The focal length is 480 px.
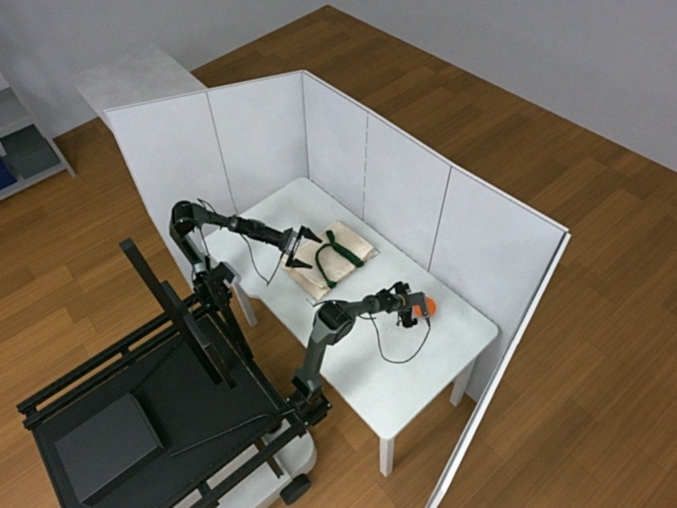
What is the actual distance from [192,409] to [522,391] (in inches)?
62.90

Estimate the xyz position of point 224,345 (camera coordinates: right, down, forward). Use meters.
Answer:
(-0.425, 0.341, 1.794)

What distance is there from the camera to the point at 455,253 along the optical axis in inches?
69.77

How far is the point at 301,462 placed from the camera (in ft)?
6.81

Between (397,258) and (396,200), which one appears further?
(397,258)

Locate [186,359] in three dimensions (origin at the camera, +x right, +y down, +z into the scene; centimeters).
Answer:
(-56.0, 38.8, 177.0)

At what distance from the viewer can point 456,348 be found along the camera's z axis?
1.75 m

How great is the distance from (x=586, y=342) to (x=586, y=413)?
0.38 meters

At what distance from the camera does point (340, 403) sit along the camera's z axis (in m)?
2.41

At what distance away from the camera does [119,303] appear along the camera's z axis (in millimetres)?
2871

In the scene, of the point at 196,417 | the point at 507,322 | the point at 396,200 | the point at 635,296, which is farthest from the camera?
the point at 635,296

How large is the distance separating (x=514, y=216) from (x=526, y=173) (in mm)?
2025

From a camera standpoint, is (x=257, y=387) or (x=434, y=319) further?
(x=434, y=319)

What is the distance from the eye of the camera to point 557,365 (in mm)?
2453

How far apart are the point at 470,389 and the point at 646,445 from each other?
0.81 m

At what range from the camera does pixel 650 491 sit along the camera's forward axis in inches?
81.95

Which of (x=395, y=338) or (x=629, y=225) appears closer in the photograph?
(x=395, y=338)

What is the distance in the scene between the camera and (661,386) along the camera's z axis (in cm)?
235.1

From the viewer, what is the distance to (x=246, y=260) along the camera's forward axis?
206.4cm

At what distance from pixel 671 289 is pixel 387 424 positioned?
2.03m

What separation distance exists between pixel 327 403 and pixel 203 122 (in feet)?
4.06

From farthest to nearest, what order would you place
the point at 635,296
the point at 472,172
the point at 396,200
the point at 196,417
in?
1. the point at 472,172
2. the point at 635,296
3. the point at 396,200
4. the point at 196,417

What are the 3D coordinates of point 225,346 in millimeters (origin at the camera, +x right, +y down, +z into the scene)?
(-422, 343, 1792)
